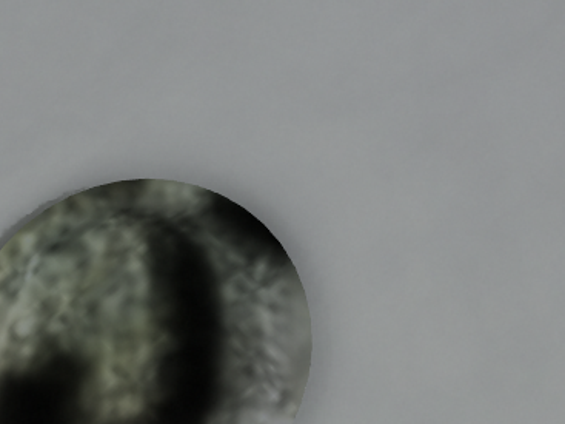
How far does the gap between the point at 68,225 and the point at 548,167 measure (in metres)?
0.077

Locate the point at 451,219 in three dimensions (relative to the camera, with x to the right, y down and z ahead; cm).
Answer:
(2.6, 0.1, 15.7)

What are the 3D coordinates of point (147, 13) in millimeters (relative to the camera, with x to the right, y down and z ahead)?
(-24, -35, 178)

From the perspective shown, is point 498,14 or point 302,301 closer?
point 302,301

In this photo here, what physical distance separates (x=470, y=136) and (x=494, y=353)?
1.42 inches

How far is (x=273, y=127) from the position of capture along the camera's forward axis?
0.167m

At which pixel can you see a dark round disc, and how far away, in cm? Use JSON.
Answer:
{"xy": [147, 312], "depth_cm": 14.8}

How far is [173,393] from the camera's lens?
143 mm

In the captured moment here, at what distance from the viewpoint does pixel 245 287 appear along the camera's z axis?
0.150 metres

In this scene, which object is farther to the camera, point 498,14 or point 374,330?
point 498,14

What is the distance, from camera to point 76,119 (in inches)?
6.73

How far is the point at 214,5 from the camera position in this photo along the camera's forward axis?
0.583 feet

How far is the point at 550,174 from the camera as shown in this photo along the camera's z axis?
159 millimetres

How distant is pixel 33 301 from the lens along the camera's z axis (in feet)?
0.495

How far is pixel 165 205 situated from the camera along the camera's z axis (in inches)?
6.26

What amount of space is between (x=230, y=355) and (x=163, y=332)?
0.035 ft

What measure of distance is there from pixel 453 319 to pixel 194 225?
0.042 m
